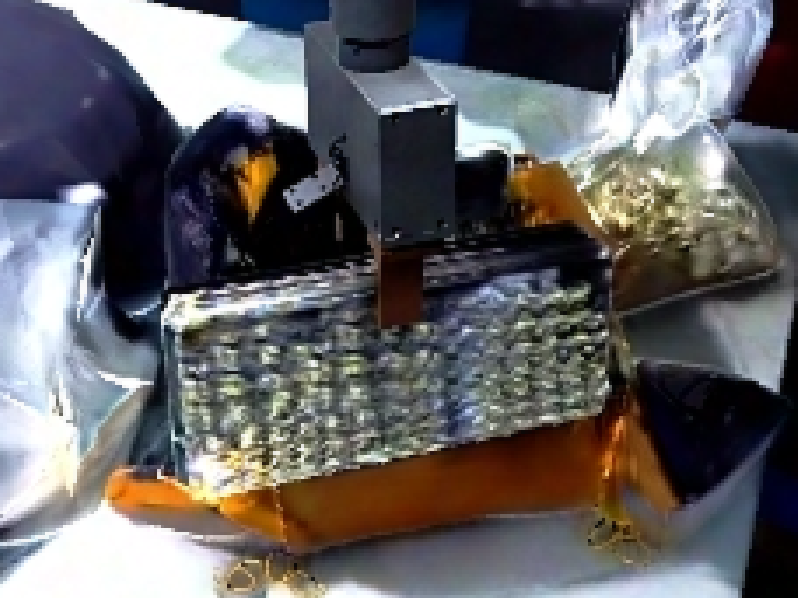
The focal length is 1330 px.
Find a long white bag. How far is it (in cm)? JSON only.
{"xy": [719, 5], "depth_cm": 132.9}
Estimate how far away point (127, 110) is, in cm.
121.2
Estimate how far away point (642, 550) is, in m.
1.00
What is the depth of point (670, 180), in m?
1.24
